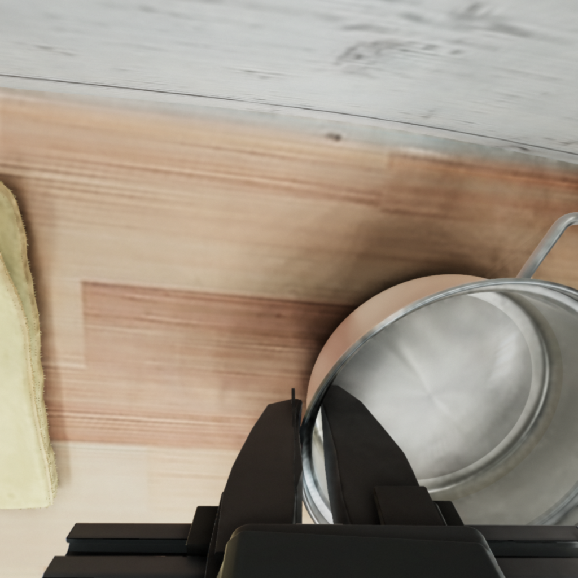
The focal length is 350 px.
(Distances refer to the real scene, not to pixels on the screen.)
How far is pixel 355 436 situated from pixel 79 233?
0.10 metres

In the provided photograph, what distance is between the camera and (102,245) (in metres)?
0.10

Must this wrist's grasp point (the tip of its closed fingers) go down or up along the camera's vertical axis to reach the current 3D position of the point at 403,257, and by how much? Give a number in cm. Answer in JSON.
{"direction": "up", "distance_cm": 5.3}

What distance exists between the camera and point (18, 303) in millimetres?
100

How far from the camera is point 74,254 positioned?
0.10m

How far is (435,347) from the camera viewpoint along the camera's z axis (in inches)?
4.70

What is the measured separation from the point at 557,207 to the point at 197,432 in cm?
14.3

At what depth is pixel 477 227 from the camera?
111mm

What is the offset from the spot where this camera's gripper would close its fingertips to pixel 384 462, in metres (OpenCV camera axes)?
(0.015, -0.004, -0.031)

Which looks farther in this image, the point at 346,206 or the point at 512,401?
the point at 512,401

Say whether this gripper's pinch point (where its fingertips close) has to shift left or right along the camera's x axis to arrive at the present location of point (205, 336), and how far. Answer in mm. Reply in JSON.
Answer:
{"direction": "left", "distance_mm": 34}

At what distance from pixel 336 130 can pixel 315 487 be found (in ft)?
0.34

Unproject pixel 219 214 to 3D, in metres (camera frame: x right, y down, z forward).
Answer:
(-0.021, -0.022, 0.105)

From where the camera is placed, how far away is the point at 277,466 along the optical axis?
0.07 meters

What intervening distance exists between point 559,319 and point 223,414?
0.372ft

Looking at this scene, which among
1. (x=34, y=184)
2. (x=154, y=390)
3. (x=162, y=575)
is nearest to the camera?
(x=162, y=575)

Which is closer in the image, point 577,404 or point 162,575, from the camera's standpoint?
point 162,575

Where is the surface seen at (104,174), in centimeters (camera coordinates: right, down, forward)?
(-5.3, -3.3, 9.9)

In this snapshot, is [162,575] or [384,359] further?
[384,359]

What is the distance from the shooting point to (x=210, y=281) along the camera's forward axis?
4.34 inches

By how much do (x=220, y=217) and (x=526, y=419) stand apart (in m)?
0.13

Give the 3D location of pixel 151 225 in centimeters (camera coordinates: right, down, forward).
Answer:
(-4.1, -1.9, 10.4)

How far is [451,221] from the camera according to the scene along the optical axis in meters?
0.11

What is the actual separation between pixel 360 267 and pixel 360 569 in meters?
0.09

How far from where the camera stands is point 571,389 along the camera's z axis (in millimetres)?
117

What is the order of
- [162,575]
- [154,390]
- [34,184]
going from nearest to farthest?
[162,575]
[34,184]
[154,390]

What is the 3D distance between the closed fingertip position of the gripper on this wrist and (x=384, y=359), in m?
0.03
